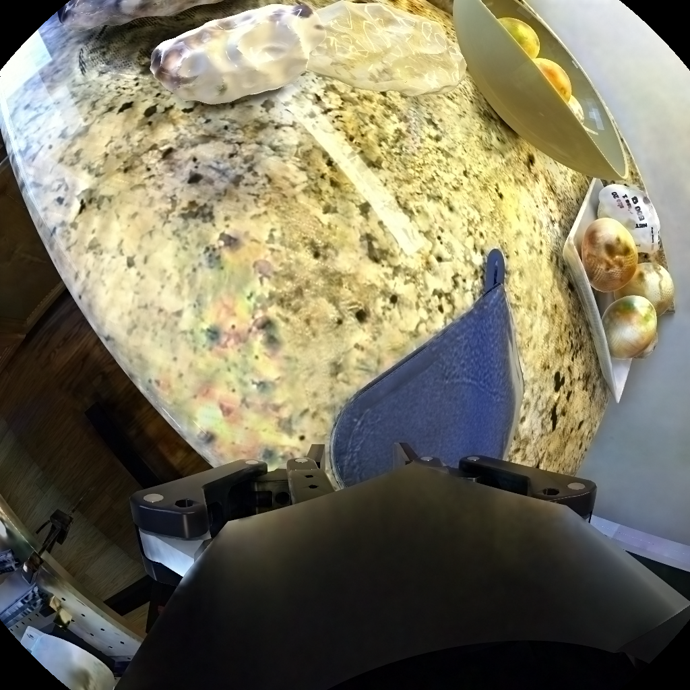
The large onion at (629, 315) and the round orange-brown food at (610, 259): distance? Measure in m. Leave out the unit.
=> 0.075
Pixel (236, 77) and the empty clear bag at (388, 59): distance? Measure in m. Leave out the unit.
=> 0.125
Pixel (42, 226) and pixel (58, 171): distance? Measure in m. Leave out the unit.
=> 0.037
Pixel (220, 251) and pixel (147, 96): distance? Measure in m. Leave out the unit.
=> 0.136
